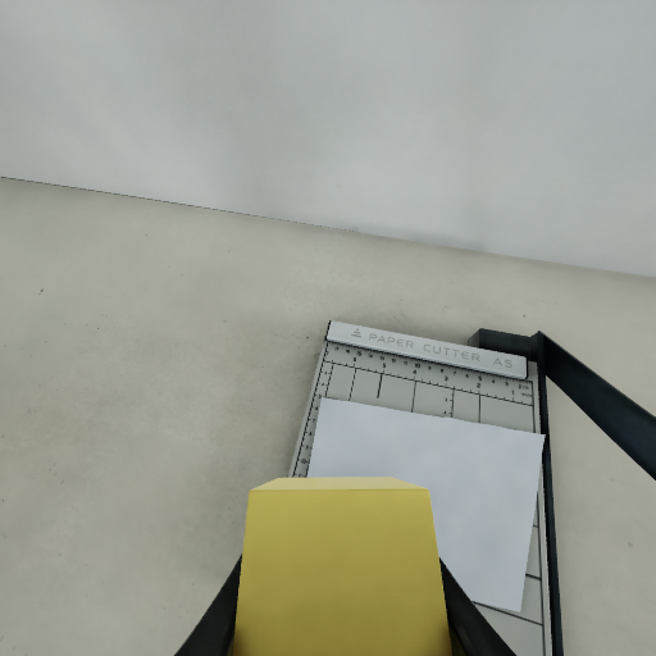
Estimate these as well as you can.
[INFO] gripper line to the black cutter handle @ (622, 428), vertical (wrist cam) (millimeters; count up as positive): 31
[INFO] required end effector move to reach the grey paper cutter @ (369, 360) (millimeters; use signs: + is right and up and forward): [32, 44, 134]
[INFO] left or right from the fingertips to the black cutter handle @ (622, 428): right
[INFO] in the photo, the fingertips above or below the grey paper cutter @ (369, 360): below
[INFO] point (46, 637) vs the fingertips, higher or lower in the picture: lower
